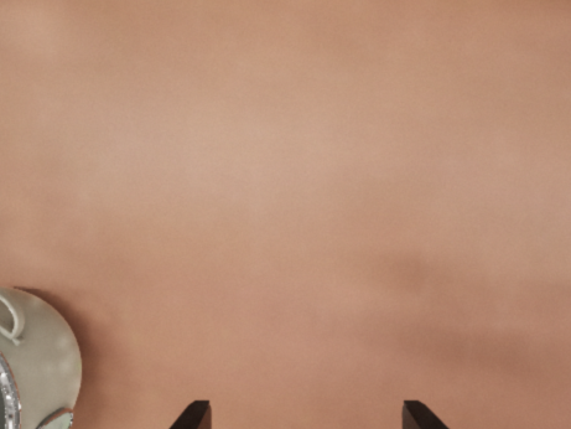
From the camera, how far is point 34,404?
1.415ft

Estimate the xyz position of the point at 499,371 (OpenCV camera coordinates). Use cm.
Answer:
(30.3, 22.2, 50.9)

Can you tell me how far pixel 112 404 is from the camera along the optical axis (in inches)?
21.66

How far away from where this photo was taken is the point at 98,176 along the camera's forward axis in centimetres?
55.0

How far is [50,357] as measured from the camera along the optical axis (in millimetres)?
464

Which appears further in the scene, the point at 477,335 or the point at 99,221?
the point at 99,221

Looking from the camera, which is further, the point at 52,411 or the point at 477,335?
the point at 477,335

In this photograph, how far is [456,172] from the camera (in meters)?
0.51

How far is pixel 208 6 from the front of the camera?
0.54 m

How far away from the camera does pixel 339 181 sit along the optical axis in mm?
524

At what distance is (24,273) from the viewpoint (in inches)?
22.01

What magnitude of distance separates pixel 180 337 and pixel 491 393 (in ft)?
1.49

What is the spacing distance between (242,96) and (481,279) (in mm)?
429

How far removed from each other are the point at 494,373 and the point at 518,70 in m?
0.43

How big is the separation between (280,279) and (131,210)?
242mm

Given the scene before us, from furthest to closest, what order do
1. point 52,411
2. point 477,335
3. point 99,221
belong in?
1. point 99,221
2. point 477,335
3. point 52,411

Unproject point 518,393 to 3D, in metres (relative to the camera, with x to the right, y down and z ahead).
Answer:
(0.329, 0.253, 0.507)

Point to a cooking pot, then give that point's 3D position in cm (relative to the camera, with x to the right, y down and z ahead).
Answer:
(45, 381), at (-29.1, 20.2, 44.9)
